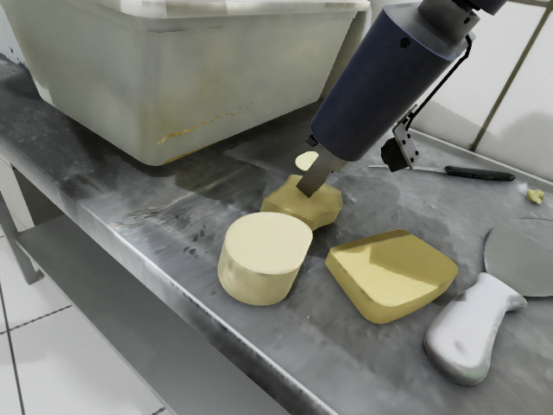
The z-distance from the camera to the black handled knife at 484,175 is 18 inches.
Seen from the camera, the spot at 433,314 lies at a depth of 11 inches.
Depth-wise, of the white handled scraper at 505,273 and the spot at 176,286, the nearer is the spot at 176,286.
